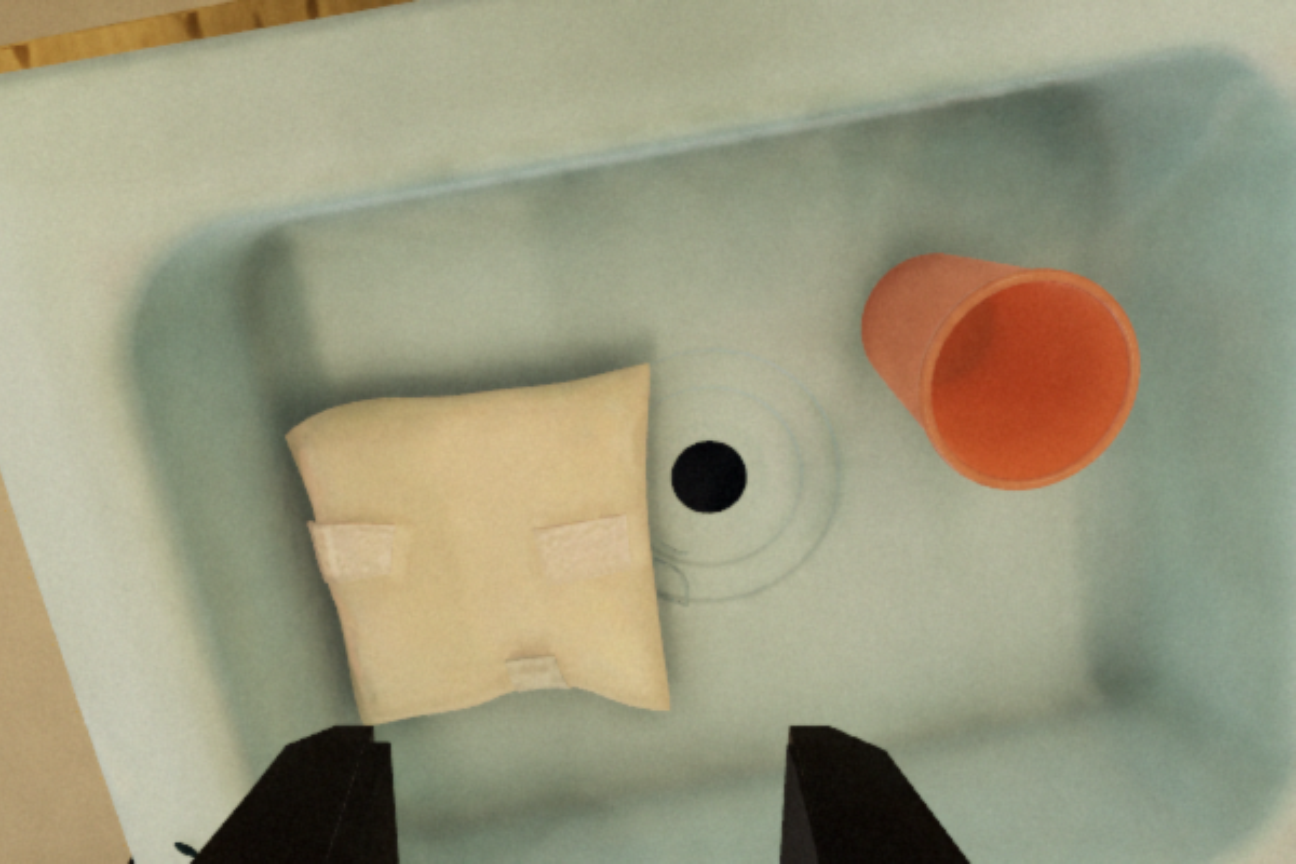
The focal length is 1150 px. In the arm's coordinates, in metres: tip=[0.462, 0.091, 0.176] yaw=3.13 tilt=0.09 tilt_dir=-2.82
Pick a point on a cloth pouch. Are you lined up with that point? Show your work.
Cloth pouch: pixel (502, 577)
Where the gripper would land: (557, 539)
Gap right in the picture ≈ -0.012 m
Gap up in the picture ≈ -0.010 m
Picture right, in the arm's axes = (cos(yaw), sin(yaw)) = (cos(3.13), sin(3.13)) = (-1.000, 0.012)
Picture up, in the arm's axes = (-sin(yaw), cos(yaw)) = (-0.012, -1.000)
Move = gap right × picture right + gap up × picture up = -0.012 × (-1.000, 0.012) + (-0.010) × (-0.012, -1.000) = (0.012, 0.010) m
Target = tip + move = (0.462, 0.091) + (0.012, 0.010) = (0.474, 0.101) m
Length of the move = √(0.012² + 0.010²) = 0.016 m
Lined up (within 0.02 m)? 0.016 < 0.02, so yes
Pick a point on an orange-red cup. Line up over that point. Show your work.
Orange-red cup: pixel (1046, 342)
Where the gripper would land: (557, 539)
Gap right in the picture ≈ 0.101 m
Gap up in the picture ≈ 0.042 m
Picture right, in the arm's axes = (cos(yaw), sin(yaw)) = (cos(3.13), sin(3.13)) = (-1.000, 0.012)
Picture up, in the arm's axes = (-sin(yaw), cos(yaw)) = (-0.012, -1.000)
Move = gap right × picture right + gap up × picture up = 0.101 × (-1.000, 0.012) + 0.042 × (-0.012, -1.000) = (-0.102, -0.041) m
Target = tip + move = (0.462, 0.091) + (-0.102, -0.041) = (0.360, 0.050) m
Length of the move = √((-0.102)² + (-0.041)²) = 0.110 m
Lined up before the move (within 0.02 m)? 0.110 ≥ 0.02, so no
